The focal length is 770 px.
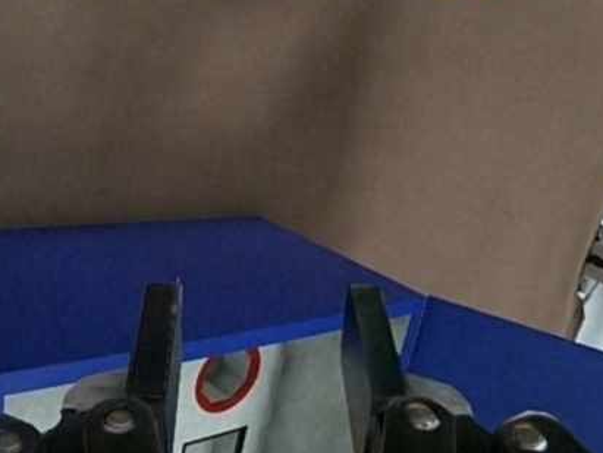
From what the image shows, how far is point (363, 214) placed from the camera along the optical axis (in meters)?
0.511

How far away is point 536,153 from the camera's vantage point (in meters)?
0.667

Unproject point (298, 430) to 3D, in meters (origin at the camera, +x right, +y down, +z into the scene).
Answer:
(-0.001, 0.113, 0.413)

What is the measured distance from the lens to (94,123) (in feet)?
1.122

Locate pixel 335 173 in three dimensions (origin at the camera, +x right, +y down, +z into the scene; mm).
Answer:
(21, -33, 476)

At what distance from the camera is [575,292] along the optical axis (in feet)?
2.727

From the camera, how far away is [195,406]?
14.97 inches

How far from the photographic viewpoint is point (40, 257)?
0.301 metres

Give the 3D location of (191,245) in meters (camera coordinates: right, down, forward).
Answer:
(-0.052, 0.009, 0.359)

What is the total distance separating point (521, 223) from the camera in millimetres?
691

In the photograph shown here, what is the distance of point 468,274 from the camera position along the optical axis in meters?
0.648

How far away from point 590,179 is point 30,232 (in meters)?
0.618

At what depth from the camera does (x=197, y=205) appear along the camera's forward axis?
404 millimetres
